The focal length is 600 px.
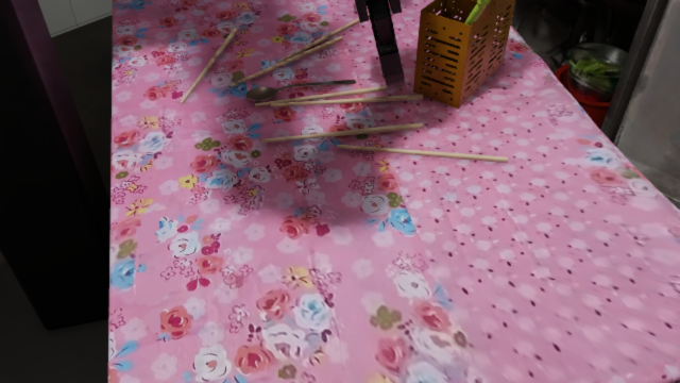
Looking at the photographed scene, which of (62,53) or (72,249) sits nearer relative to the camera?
(72,249)

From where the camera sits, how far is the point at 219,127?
0.842m

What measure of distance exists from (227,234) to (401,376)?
0.257m

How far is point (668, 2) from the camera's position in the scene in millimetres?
1510

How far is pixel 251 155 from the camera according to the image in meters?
0.796

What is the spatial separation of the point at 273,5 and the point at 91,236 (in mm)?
521

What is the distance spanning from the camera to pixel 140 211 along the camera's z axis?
28.34 inches

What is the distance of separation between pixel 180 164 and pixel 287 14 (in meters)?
0.429

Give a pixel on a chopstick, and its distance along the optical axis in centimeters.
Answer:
[395, 97], 88.1 centimeters

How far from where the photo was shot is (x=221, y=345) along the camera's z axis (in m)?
0.584

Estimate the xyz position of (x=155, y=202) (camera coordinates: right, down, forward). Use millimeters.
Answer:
(-223, 14, 730)

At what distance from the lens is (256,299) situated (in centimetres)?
62.4

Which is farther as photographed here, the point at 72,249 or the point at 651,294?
the point at 72,249

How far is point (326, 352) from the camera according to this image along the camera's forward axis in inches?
22.76

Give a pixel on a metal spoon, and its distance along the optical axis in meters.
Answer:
(259, 96), 0.894 meters

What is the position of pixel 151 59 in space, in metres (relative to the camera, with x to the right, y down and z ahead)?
(-0.304, -0.213, 0.974)

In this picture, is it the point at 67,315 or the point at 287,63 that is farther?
the point at 67,315

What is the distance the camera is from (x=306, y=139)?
32.30 inches

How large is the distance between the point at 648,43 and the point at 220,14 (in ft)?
3.684

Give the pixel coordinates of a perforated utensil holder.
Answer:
[441, 31]
